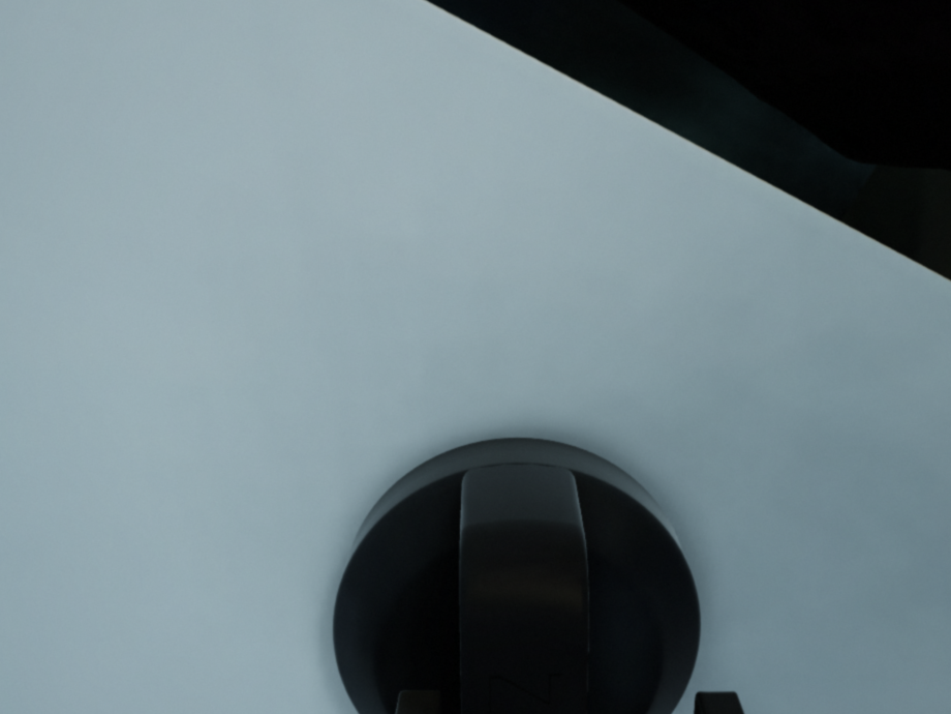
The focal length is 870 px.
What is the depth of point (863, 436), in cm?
18.3
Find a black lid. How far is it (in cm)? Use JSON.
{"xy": [538, 586], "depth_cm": 13.4}
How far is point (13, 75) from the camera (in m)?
0.159
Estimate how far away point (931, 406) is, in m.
0.182
